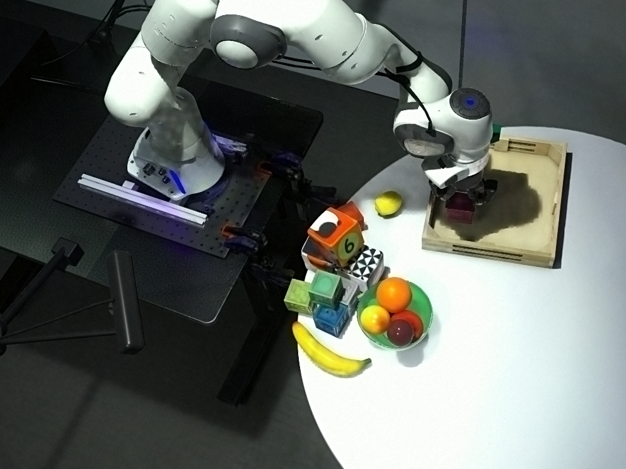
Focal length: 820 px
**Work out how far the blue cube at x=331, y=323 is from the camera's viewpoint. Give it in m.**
1.67 m.

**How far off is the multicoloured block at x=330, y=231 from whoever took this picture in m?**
1.65 m.

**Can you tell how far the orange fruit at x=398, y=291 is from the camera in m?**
1.62 m.

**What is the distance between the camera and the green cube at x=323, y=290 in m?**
1.66 m.

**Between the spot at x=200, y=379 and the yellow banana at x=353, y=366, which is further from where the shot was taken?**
The spot at x=200, y=379.

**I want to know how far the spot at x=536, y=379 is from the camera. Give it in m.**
1.62 m.

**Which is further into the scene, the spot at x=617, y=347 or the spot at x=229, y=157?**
The spot at x=229, y=157.

